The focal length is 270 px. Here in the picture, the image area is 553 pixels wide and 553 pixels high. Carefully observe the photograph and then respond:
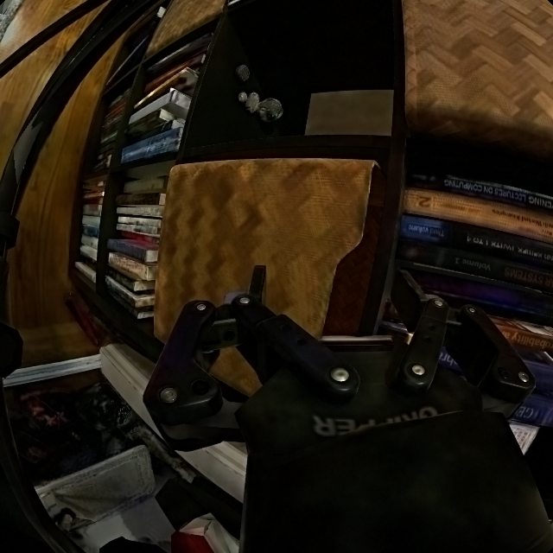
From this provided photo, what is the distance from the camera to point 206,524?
410 millimetres

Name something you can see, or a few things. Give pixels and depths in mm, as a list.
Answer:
- slim dark book (420, 181): 238 mm
- black book (540, 281): 174 mm

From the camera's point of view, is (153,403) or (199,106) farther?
(199,106)

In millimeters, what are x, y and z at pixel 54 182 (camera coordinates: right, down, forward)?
(-830, -350, 709)

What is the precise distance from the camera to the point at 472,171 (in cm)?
21.3

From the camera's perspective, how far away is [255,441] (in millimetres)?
61

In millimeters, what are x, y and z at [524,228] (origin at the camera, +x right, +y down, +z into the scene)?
(247, -48, 182)

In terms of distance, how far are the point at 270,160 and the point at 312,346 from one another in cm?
26.0

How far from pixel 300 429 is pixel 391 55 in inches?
26.91

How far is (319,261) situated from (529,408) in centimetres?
28.5

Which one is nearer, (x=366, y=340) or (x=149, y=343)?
(x=366, y=340)

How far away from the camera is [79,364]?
928 mm

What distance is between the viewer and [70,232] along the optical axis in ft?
2.69

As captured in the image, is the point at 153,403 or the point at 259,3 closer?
the point at 153,403

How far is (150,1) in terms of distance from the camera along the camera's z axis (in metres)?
0.03

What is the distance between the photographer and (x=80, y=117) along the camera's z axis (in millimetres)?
709

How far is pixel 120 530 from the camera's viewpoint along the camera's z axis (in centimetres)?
66.0

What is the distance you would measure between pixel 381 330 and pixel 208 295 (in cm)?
22.1
